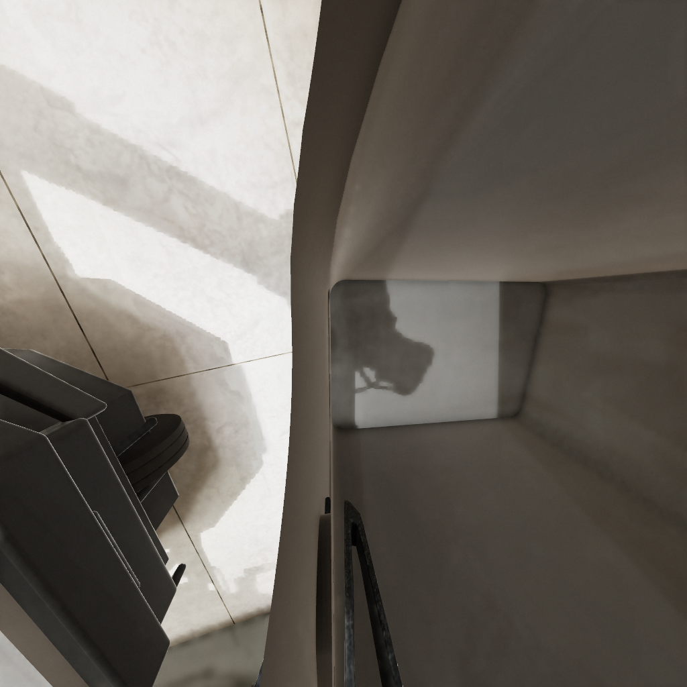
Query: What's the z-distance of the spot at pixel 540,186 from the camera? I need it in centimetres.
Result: 5.1
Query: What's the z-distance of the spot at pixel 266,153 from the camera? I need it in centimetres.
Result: 26.7
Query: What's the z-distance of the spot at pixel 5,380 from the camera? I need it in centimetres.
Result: 14.1
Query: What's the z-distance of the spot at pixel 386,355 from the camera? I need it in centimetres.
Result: 30.0
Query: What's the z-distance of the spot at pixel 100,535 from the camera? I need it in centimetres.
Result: 14.0
